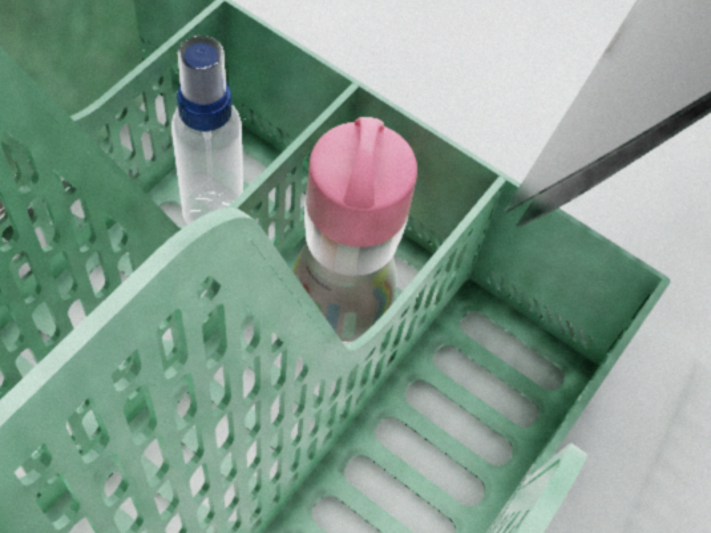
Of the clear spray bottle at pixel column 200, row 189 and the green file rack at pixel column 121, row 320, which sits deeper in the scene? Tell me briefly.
The clear spray bottle, by depth.
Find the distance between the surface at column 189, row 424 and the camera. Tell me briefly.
Roughly 24.2 centimeters.
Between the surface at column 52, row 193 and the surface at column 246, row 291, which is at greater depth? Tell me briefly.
The surface at column 52, row 193, I'd say.
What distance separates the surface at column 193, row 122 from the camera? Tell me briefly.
Depth: 41.7 centimeters.
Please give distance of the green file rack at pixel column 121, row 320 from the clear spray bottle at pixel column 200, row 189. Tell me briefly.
Straight line: 28.8 centimeters.
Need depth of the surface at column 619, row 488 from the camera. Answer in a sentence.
I'd estimate 45.2 centimeters.
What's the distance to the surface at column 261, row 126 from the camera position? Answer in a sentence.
It's roughly 52.3 centimeters from the lens.
